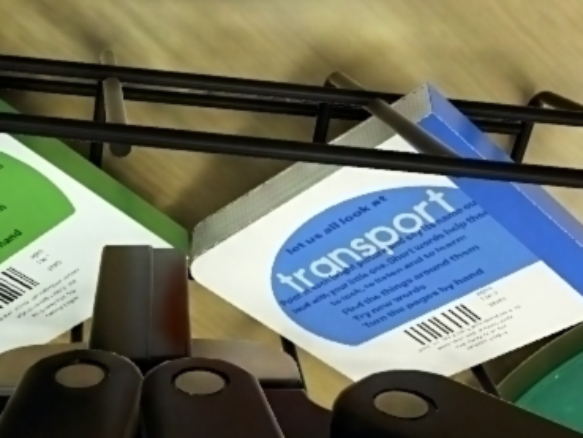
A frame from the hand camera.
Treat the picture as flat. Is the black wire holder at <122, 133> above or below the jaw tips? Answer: The black wire holder at <122, 133> appears above the jaw tips in the picture.
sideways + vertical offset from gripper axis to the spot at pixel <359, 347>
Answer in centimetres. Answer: To line the gripper up with the spot at pixel <359, 347> in its own frame, it should move 6.8 centimetres to the right and 7.6 centimetres down.
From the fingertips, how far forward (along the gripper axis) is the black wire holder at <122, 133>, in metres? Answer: 0.046 metres forward.
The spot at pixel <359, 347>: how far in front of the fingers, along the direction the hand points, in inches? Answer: About 5.7 inches along the axis.
